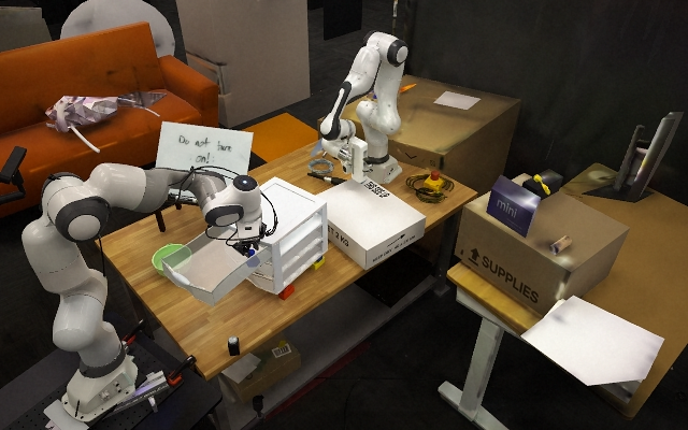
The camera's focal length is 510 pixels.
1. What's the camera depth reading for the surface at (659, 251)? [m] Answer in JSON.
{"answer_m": 2.08}
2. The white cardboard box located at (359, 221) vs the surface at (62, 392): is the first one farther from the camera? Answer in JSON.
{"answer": true}
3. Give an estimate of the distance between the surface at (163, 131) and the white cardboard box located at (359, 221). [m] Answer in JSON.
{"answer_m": 0.90}
